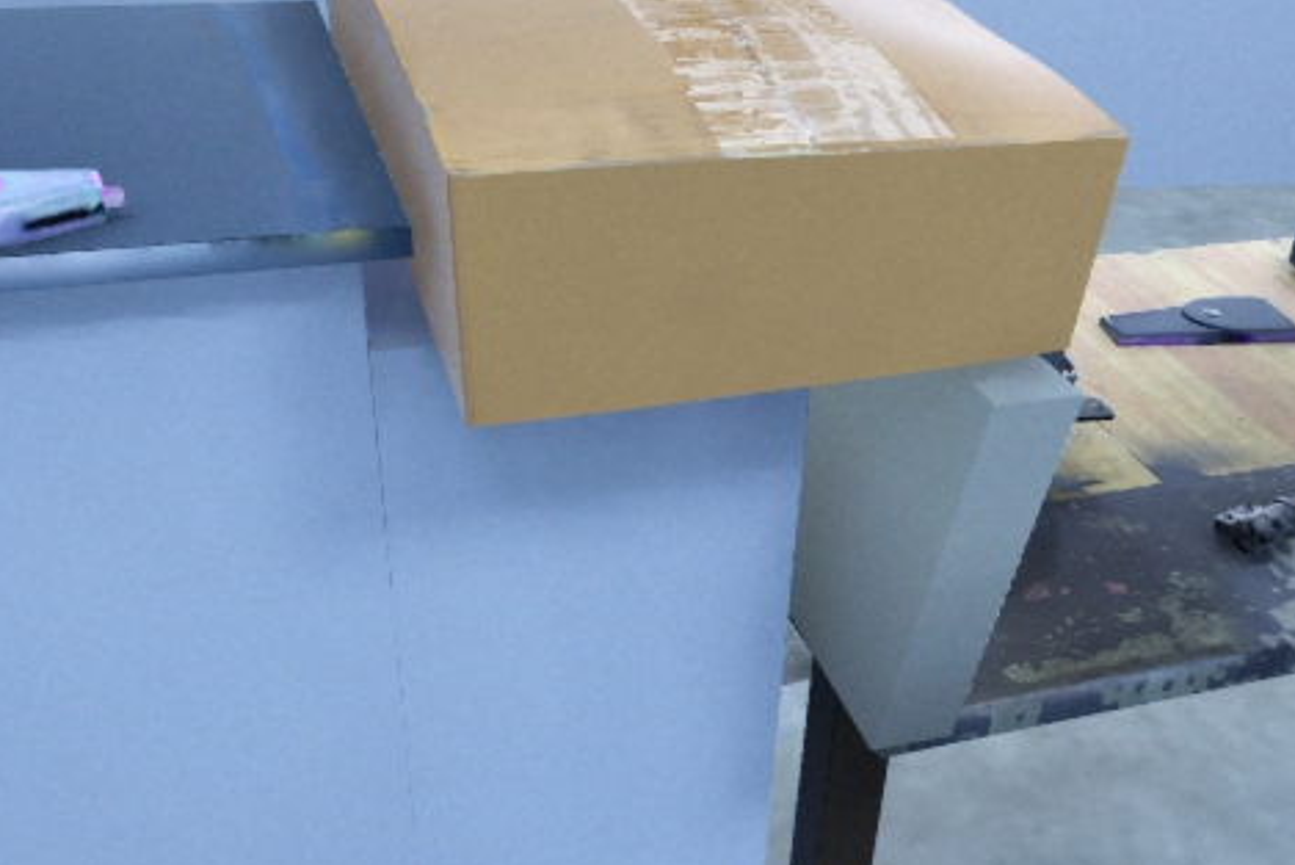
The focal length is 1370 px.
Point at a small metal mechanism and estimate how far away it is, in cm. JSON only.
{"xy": [1260, 523], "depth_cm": 75.3}
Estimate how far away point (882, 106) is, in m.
0.477
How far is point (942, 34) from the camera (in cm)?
54.8
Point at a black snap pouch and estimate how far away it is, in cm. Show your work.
Pixel: (1180, 327)
Edges: (1099, 323), (1289, 319)
Span in pixels = √((1289 − 1099)² + (323 − 319)²) = 190 px
Physical span ≈ 14.2 cm
Distance = focal length × physical span / span in pixels = 1370 × 14.2 / 190 = 102.4 cm
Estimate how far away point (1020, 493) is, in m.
0.544
